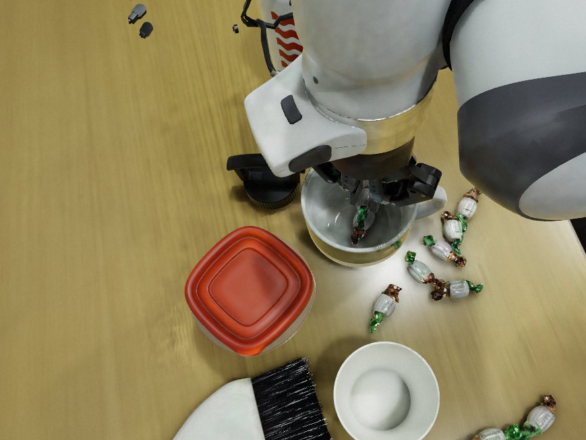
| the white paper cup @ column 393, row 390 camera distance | 503 millimeters. |
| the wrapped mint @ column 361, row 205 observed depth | 526 millimeters. |
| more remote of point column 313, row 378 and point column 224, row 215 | Point column 224, row 215. |
